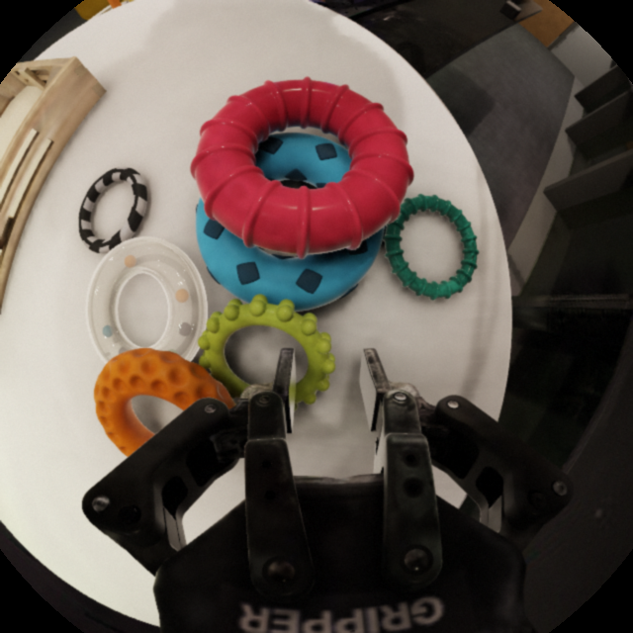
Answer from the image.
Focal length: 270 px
Question: sideways and vertical correction to aim the gripper at the red ring at x=348, y=117? Report lengths in cm. Roughly is fine. Leave out the unit. Count right and down as positive.
Answer: +1, -12

Question: Is the clear ring at x=192, y=289 located at the right of the gripper, in this picture? Answer yes or no.
Answer: No

Question: Looking at the gripper, is the dark green ring at x=466, y=269 off to its left or its right?
Answer: right

Question: Which is more near to the fingers, the spot at x=133, y=300 or the spot at x=193, y=66?
Answer: spot at x=133, y=300

Question: Robot, how far forward along the gripper's axis is the dark green ring at x=466, y=269 from your fingertips? Report lengths in cm. Roughly is fine. Leave out the unit.
Answer: 3

Question: fingertips to the spot at x=403, y=91 under 30 cm? Answer yes or no.
Answer: Yes

